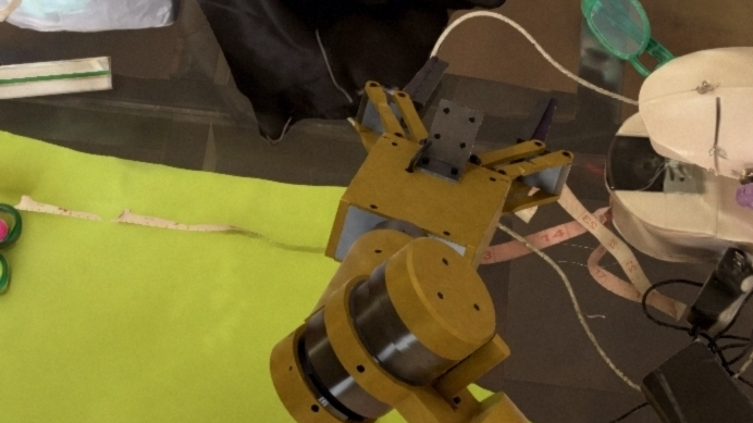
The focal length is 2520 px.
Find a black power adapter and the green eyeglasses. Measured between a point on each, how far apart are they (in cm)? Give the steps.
Black power adapter: at (733, 421), depth ≈ 164.6 cm
Green eyeglasses: at (603, 12), depth ≈ 178.1 cm
Difference in the image plane ≈ 28.3 cm
Depth difference = 178.1 - 164.6 = 13.5 cm
Distance = √(difference in the image plane² + depth difference²) = √(28.3² + 13.5²) = 31.4 cm
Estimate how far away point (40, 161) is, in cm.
174.5
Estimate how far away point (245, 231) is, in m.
1.723
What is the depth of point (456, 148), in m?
1.485
